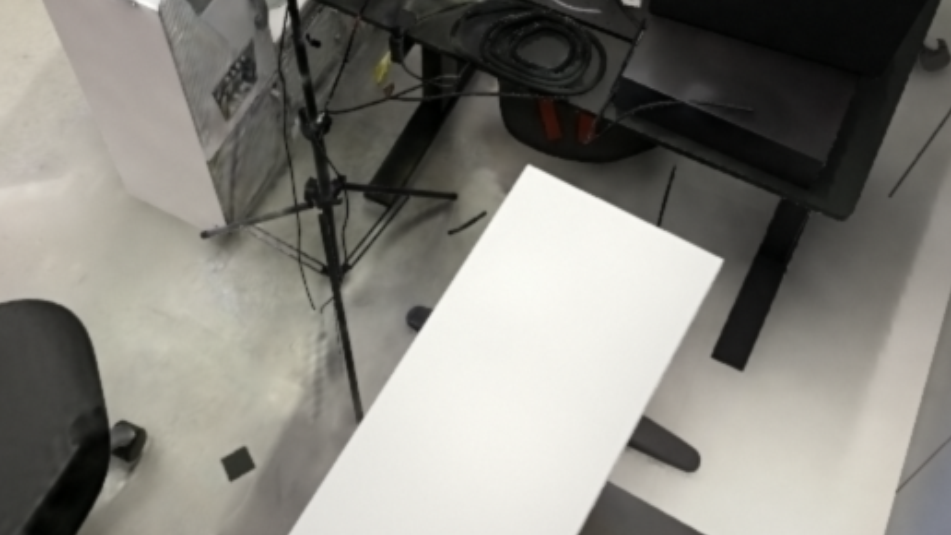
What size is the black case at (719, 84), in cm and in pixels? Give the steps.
Real size ≈ 34.0 cm
Endpoints: (634, 49), (836, 134)
Size in the image = sqrt((836 - 634)^2 + (134 - 49)^2) = 219 px
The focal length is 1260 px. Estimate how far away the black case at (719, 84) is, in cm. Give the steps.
Depth = focal length * real size / size in the image = 1260 * 34.0 / 219 = 195.6 cm
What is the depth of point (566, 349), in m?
1.78
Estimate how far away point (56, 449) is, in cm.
205.7
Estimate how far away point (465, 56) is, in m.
2.15
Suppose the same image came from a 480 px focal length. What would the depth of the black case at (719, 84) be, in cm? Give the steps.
Depth = focal length * real size / size in the image = 480 * 34.0 / 219 = 74.5 cm
